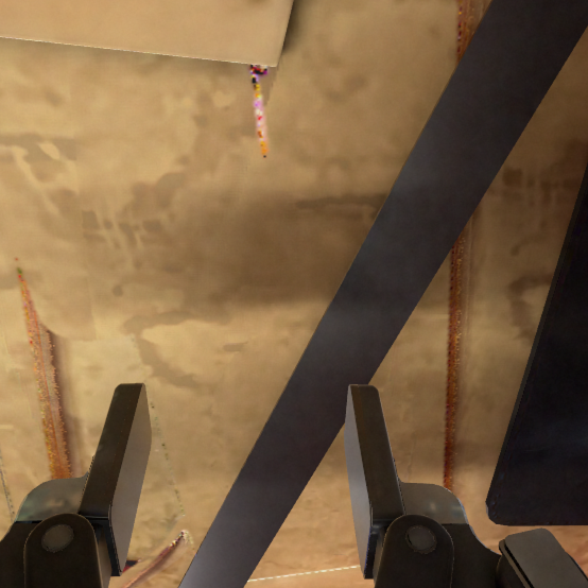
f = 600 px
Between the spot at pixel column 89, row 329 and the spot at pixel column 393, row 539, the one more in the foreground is the spot at pixel column 393, row 539.
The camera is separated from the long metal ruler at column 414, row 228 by eighteen centimetres.
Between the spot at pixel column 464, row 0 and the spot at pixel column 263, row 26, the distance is five centimetres.
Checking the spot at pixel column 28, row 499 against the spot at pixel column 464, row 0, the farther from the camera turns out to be the spot at pixel column 464, row 0.
